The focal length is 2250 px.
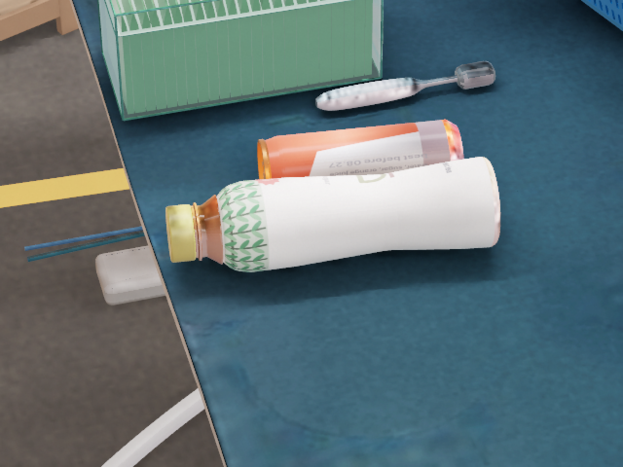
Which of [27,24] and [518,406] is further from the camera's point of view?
[27,24]

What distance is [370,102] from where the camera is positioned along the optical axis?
5.562 feet

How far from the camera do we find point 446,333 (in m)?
1.509

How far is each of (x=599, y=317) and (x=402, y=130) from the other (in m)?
0.197

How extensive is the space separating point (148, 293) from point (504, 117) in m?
1.002

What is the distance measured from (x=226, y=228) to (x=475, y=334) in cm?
18.2

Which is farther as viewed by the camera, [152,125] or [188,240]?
[152,125]

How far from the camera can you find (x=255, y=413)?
4.762ft

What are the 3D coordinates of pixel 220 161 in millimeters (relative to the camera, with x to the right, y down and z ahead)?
(-67, -53, 1654)

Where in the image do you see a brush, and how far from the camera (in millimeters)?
(463,75), 1707 millimeters

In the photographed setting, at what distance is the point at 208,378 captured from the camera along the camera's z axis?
1477mm

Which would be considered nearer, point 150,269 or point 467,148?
point 467,148

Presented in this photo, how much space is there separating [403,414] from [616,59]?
0.428m

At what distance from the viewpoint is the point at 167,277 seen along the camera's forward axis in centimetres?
155.4

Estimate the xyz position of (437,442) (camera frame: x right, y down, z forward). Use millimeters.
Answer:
(80, 133, 1431)

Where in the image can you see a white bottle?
[345, 230]

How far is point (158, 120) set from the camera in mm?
1692

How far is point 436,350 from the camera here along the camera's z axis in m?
1.496

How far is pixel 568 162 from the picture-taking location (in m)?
1.649
